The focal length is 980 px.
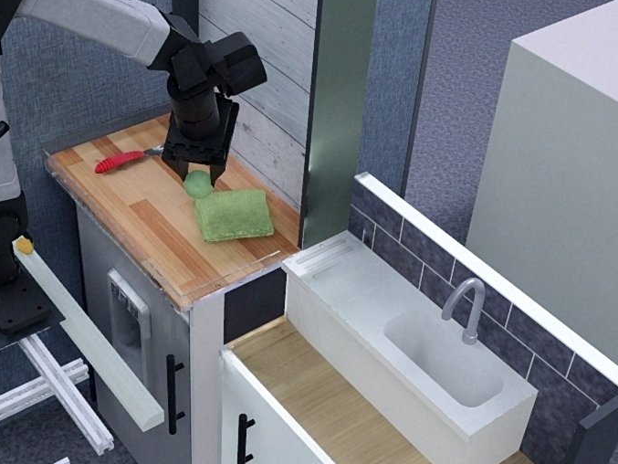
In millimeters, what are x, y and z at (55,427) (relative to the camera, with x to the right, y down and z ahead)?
(-485, 373, 1869)

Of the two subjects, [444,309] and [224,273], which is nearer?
[444,309]

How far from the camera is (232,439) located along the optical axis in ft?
4.880

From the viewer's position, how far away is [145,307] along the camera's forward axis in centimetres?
145.0

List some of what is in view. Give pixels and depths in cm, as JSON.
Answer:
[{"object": "red handled fork", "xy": [99, 168], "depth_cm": 149.5}, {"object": "green cloth", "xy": [220, 212], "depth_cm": 143.6}]

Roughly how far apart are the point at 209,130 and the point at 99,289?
1.476 ft

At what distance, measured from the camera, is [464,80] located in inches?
115.61

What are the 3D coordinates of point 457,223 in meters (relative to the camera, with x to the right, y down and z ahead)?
(0.364, -0.021, 2.423)

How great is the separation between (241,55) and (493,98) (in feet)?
5.860

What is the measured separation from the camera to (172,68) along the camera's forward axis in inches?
45.41

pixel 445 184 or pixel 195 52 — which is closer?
pixel 195 52

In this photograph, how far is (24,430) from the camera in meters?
1.857

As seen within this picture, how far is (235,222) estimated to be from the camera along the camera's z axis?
4.663 ft

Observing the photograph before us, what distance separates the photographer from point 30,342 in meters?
1.219

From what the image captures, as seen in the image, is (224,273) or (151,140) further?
(151,140)

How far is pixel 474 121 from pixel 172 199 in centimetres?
148.9

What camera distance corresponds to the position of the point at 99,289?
159.8cm
